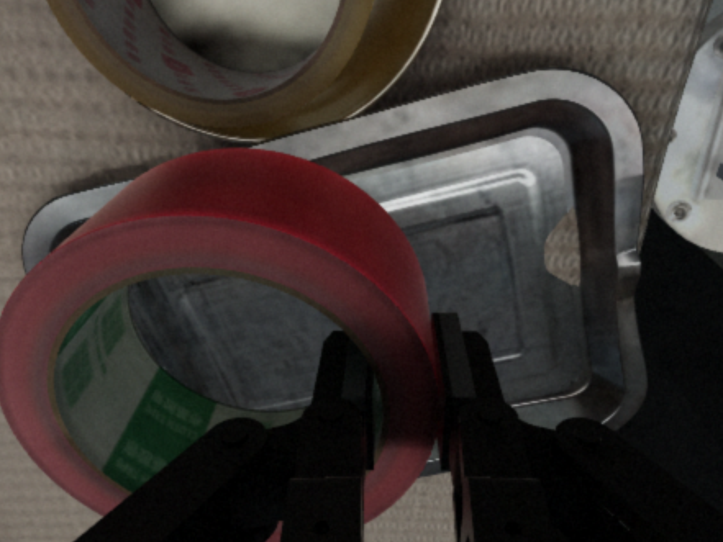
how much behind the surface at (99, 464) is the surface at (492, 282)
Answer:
11.4 cm.
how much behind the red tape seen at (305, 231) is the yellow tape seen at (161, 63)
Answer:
7.2 cm.
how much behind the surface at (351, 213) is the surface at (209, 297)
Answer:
13.4 cm.
